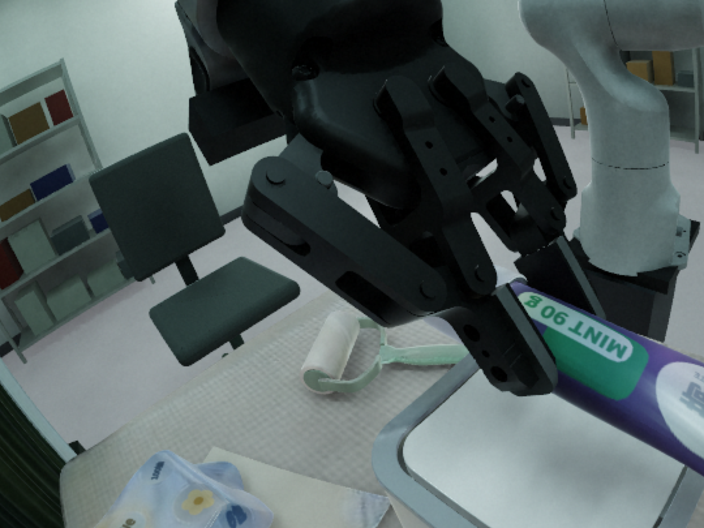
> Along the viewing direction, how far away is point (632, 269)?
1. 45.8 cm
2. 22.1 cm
1. 45.8 cm
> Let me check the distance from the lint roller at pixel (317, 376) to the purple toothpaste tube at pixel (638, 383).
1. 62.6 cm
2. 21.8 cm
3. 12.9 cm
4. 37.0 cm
4. 37.0 cm
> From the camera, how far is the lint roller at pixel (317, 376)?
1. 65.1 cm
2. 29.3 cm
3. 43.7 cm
3. 43.7 cm
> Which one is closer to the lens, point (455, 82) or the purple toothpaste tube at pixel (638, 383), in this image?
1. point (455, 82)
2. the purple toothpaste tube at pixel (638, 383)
2. the purple toothpaste tube at pixel (638, 383)
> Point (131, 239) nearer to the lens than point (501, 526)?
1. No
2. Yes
1. No
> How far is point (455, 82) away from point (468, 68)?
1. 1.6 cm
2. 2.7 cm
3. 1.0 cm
2. 2.7 cm
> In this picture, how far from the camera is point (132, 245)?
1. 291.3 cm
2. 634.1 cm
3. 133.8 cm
3. 133.8 cm
